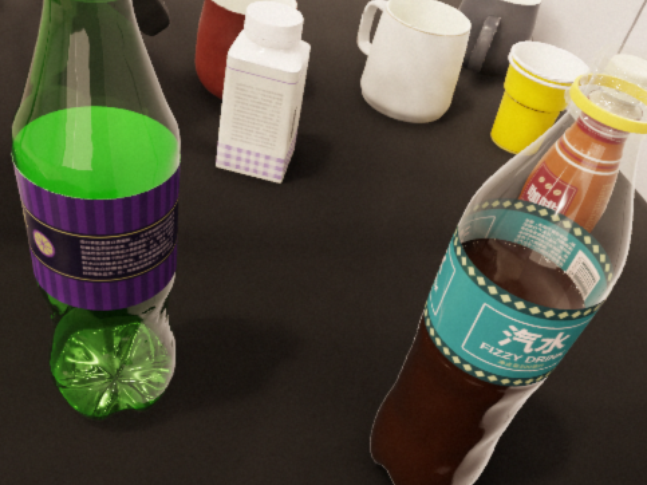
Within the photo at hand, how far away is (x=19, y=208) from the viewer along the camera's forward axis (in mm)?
443

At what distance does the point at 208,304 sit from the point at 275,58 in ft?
0.59

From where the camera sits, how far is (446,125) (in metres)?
0.64

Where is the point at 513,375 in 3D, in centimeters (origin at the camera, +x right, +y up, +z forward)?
(7.6, -5.3, 24.9)

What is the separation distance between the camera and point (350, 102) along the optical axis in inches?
25.13

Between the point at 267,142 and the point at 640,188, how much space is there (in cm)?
37.1

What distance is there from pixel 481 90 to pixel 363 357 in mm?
424

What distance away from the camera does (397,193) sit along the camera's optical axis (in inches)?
21.19

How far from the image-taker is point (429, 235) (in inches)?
19.86

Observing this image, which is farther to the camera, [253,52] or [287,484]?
[253,52]

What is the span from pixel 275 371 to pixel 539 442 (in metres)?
0.16

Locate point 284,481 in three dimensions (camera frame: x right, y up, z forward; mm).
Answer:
(-20, -125, 329)

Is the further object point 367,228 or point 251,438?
point 367,228

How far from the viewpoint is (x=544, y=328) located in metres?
0.23

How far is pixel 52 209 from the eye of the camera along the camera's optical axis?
234mm

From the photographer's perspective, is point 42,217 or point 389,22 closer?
point 42,217

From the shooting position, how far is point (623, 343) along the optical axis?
45.2 centimetres

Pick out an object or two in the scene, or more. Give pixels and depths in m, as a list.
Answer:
- white yogurt carton [275,43]: 0.451 m
- white cup [429,28]: 0.652 m
- cola [519,314]: 0.227 m
- green soda bottle [109,248]: 0.247 m
- paper cup [536,59]: 0.618 m
